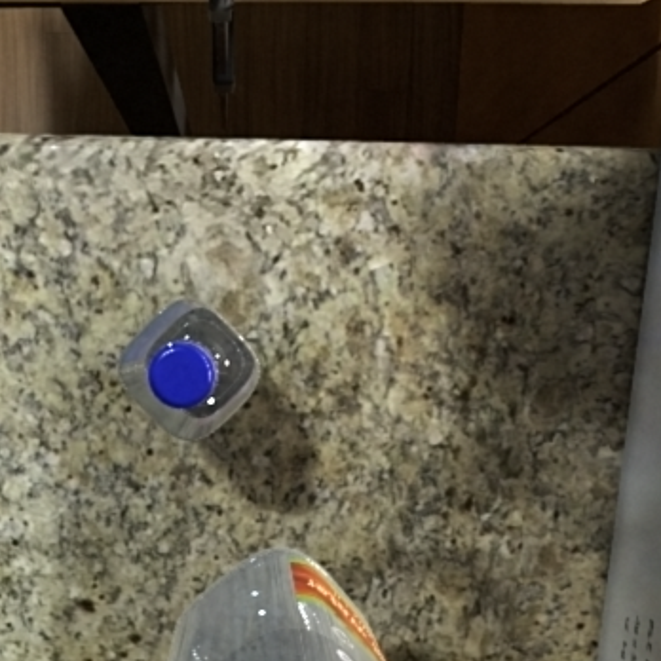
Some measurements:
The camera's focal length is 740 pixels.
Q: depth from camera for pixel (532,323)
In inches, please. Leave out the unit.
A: 21.1
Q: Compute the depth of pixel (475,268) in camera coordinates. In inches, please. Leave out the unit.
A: 20.9
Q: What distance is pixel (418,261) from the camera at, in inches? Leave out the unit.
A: 20.8
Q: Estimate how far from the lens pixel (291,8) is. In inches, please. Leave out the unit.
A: 56.9
